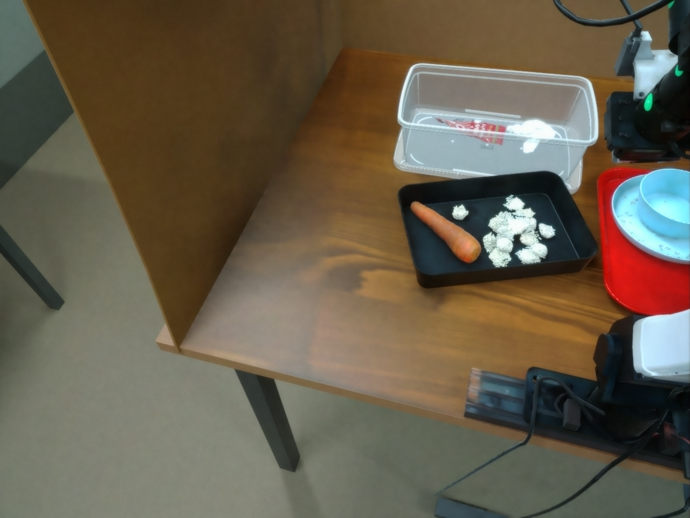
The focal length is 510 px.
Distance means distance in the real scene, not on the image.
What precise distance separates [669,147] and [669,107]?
6.9 cm

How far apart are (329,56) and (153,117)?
63.8 centimetres

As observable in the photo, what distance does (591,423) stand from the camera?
0.576 m

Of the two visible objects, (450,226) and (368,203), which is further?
(368,203)

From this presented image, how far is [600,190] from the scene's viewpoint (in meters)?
0.844

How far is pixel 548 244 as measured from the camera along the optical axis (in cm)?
80.0

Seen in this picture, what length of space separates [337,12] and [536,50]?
43.3 centimetres

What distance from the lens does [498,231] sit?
2.636 feet

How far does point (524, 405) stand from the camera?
23.51 inches

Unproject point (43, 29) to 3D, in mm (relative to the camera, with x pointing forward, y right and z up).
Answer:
(421, -247, 188)

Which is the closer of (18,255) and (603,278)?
(603,278)

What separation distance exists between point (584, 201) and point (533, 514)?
0.520 m

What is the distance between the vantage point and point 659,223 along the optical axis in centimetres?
77.4

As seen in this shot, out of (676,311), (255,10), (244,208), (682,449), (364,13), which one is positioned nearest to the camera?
(682,449)

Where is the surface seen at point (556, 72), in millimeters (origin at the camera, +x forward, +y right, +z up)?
(1098, 453, 400)

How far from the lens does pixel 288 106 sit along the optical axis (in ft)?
3.101

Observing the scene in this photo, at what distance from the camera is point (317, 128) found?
1011 mm

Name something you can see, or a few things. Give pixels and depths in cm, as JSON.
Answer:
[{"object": "orange carrot", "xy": [464, 244], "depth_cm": 76.2}]
